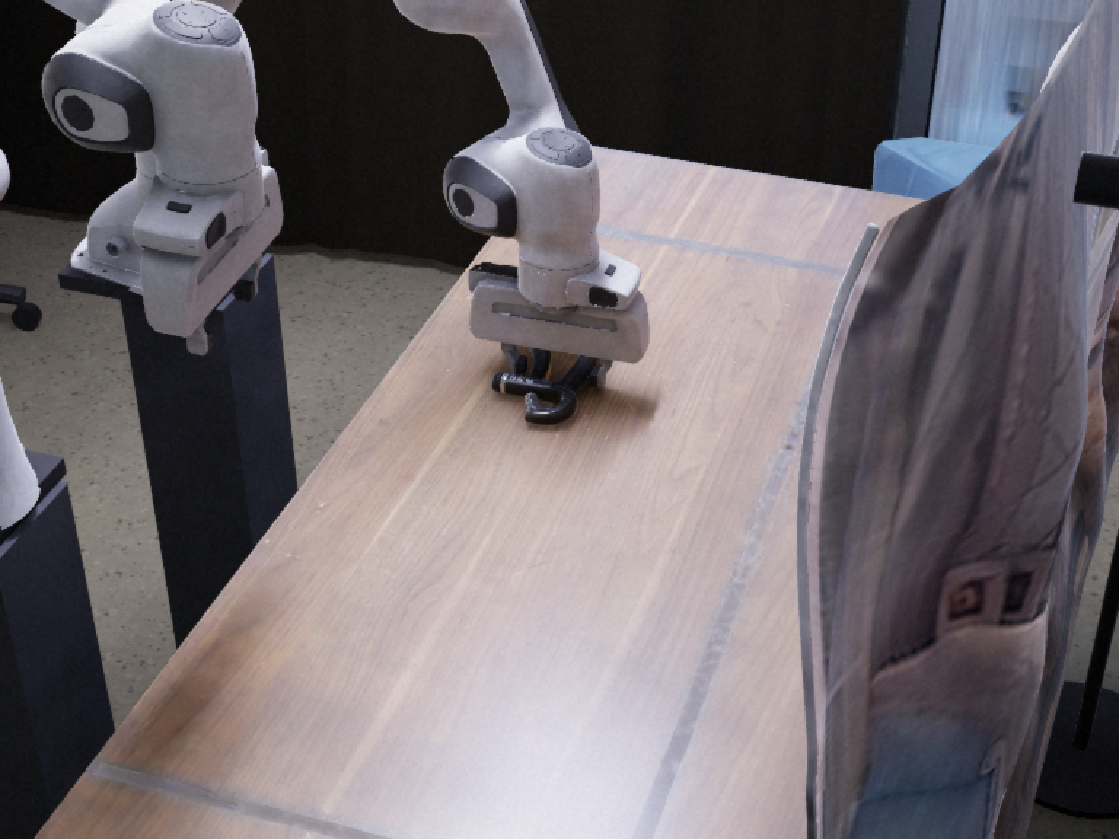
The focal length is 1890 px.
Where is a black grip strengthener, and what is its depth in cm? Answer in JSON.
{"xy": [542, 364], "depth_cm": 212.5}
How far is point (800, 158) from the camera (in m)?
3.644
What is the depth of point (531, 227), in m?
1.983
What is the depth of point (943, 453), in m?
0.964
